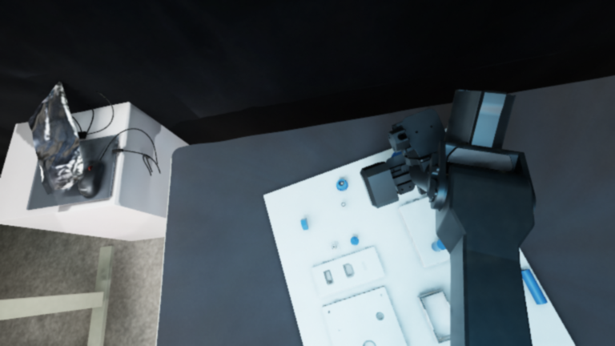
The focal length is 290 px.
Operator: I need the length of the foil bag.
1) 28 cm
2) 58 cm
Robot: 1) 28 cm
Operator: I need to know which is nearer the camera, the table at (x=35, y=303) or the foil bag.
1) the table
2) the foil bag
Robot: 2) the foil bag
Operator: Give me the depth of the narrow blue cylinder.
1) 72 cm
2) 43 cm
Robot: 2) 43 cm
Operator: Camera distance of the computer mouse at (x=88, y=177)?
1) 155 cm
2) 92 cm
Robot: 2) 92 cm
